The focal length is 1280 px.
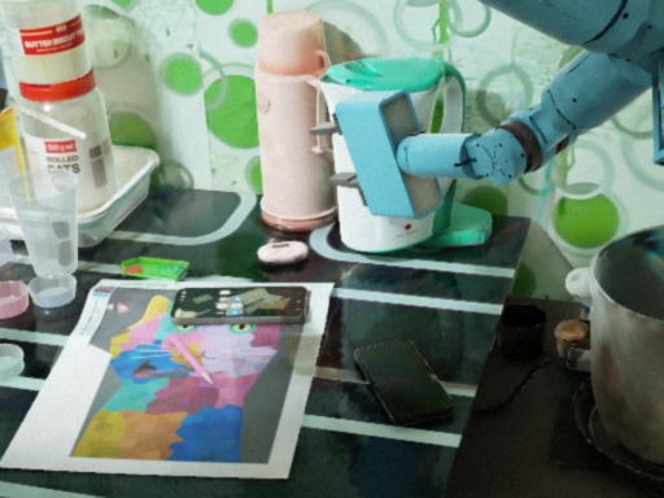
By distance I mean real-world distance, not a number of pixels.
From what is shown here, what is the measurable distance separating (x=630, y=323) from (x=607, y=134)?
0.402 meters

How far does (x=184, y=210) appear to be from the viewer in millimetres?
1855

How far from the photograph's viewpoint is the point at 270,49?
1683mm

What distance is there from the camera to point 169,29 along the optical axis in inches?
71.59

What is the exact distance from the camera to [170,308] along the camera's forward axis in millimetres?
1603

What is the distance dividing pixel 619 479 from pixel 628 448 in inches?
1.66

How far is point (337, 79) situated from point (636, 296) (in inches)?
17.81

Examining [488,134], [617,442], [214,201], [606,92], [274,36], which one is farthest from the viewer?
[214,201]

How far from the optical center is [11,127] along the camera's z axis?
5.868 feet

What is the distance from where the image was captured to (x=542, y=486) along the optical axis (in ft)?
4.784

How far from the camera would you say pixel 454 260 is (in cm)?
168.9

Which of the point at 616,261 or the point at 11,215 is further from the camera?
the point at 11,215

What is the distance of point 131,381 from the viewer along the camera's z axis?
146.0 centimetres

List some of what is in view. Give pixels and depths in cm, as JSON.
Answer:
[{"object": "small green tray", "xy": [151, 272], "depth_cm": 168.8}, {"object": "black cylindrical container", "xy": [519, 319], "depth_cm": 172.3}, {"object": "printed paper sheet", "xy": [175, 427], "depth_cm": 137.8}, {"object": "phone", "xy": [403, 380], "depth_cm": 142.3}, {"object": "black smartphone", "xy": [269, 309], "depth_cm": 156.9}]

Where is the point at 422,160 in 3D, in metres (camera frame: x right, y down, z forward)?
(0.097, -0.095, 1.375)

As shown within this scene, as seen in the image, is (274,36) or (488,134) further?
(274,36)

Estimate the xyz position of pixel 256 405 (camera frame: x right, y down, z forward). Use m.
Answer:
(-0.083, 0.171, 1.408)

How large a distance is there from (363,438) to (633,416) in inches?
12.62
